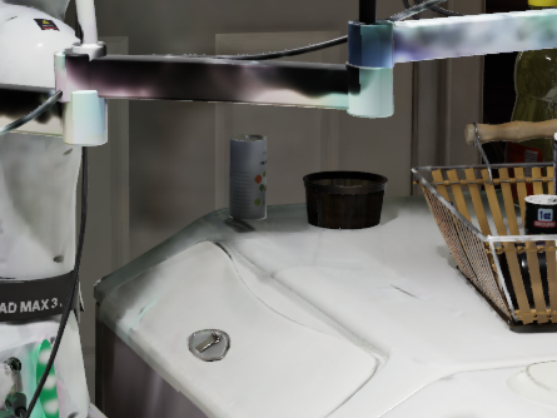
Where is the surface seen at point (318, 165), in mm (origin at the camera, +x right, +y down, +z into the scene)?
(64, -69, 4075)

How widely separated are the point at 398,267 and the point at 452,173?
10.9 cm

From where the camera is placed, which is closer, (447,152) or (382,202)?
(382,202)

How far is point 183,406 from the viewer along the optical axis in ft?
8.098

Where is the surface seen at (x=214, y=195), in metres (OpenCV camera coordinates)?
(-0.101, -0.021, 4.042)

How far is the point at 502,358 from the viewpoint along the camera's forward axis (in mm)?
2235

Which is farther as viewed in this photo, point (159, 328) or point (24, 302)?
point (159, 328)

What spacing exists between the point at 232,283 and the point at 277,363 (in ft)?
0.755

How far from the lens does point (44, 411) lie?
2.338 meters

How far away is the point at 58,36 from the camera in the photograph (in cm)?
222.5

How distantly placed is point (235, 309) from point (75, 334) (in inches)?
8.40

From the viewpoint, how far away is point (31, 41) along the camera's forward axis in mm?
2218

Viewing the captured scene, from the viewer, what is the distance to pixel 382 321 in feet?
7.727

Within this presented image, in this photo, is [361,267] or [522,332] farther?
[361,267]

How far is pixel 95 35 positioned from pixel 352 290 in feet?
2.337

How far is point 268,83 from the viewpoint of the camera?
1.773 m

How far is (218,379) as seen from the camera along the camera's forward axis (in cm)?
241.3
